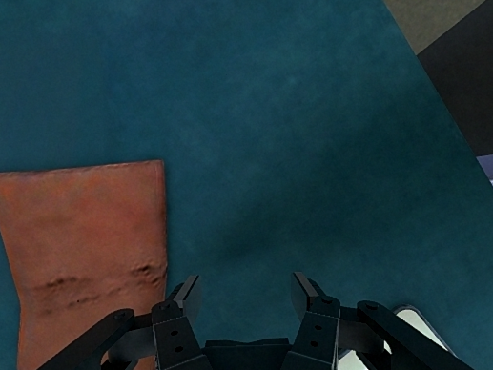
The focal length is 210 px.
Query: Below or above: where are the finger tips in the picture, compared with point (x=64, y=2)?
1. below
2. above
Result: 1
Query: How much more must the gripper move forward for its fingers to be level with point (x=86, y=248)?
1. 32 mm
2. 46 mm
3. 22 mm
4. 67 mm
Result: 1
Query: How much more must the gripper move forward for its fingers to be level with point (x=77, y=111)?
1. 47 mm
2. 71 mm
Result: 1
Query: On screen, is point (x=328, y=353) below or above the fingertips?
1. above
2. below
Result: 2
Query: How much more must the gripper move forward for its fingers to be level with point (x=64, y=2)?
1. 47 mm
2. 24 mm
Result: 1
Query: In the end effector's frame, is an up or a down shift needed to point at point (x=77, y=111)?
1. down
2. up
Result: 2
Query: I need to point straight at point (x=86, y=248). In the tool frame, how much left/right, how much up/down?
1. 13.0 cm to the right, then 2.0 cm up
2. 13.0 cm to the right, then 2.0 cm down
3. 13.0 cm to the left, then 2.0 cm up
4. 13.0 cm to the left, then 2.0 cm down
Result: 3
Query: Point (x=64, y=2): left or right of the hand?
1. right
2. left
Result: 2
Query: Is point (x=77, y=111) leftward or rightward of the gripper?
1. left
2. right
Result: 1
